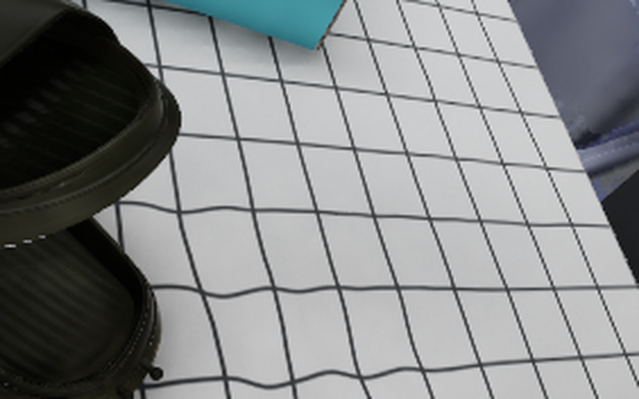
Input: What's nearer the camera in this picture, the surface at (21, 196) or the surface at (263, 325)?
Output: surface at (21, 196)
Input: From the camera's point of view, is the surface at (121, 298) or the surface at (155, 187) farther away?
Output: surface at (155, 187)
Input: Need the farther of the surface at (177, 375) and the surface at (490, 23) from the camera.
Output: surface at (490, 23)
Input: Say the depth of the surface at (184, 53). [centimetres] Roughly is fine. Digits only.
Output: 52
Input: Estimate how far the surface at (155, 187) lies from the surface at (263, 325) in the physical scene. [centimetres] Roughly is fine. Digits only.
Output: 9
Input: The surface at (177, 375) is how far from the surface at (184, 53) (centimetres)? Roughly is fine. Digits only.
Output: 20
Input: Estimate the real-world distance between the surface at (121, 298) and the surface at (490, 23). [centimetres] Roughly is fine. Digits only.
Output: 40
